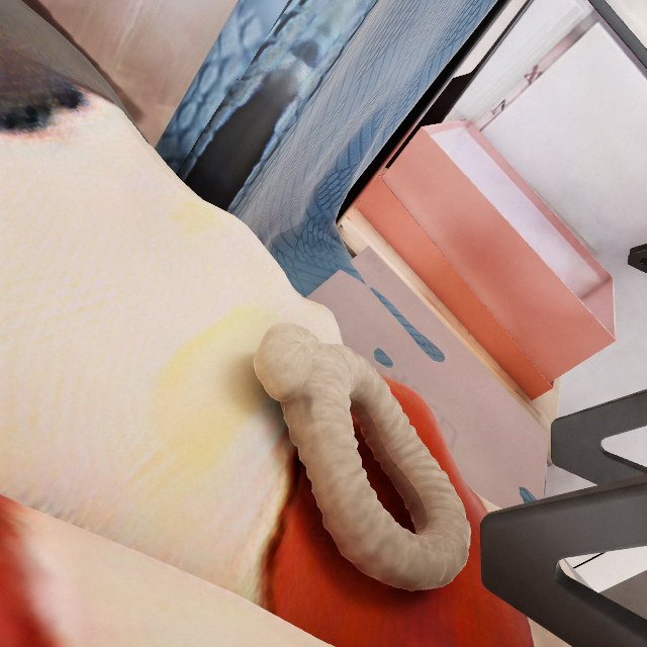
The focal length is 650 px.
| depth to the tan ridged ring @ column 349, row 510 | 15.1 centimetres |
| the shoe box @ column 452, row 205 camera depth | 74.7 centimetres |
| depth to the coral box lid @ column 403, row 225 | 77.2 centimetres |
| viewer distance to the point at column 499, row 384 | 73.8 centimetres |
